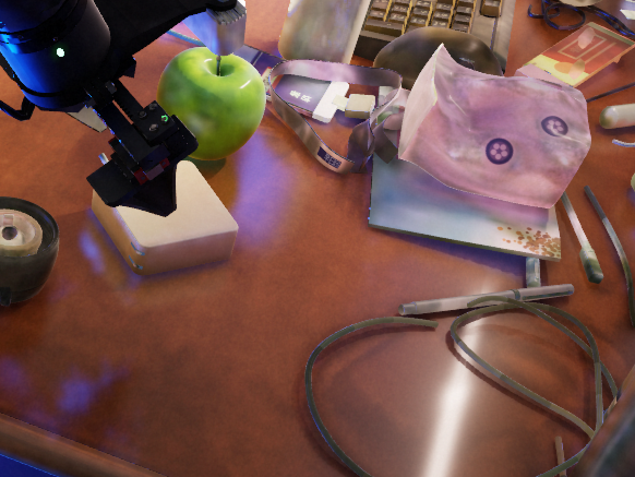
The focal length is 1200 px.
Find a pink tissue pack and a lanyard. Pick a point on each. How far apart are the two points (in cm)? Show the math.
Pink tissue pack: pixel (443, 122), depth ≈ 89.0 cm
Lanyard: pixel (358, 155), depth ≈ 95.5 cm
Offset in the image plane ≈ 5.7 cm
Depth offset = 95.5 - 89.0 = 6.5 cm
Distance = √(offset in the image plane² + depth offset²) = √(5.7² + 6.5²) = 8.6 cm
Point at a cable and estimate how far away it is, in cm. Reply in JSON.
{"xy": [326, 434], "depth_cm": 71.0}
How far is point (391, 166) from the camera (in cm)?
94.3
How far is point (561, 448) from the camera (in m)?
0.751
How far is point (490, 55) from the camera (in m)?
1.027
